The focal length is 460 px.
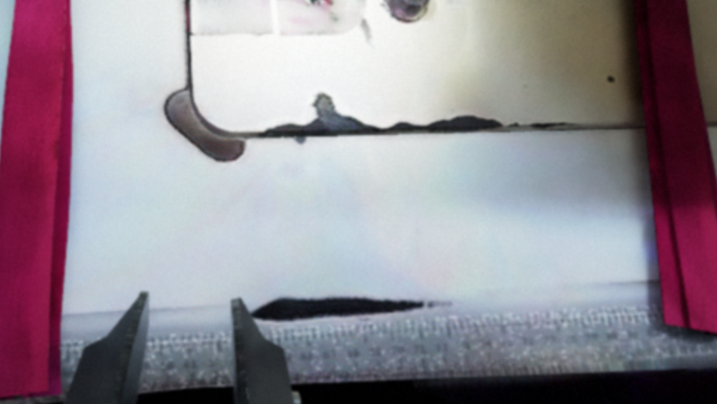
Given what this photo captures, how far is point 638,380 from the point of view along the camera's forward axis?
0.632 m

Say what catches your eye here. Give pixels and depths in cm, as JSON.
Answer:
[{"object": "pink cloth strip", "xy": [683, 128], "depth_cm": 29.1}]

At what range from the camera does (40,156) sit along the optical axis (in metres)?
0.171

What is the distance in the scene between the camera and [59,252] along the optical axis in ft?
0.557

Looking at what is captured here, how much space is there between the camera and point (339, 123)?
9.29 inches

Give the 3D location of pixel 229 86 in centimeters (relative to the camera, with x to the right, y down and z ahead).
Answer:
(-6.7, -5.8, 21.9)

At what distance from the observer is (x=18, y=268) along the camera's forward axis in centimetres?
15.9

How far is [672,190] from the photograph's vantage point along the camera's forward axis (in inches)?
10.98

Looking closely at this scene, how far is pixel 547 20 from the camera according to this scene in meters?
0.297

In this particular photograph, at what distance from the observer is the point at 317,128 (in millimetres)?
231

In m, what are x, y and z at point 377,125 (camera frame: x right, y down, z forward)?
(0.003, -0.039, 0.243)
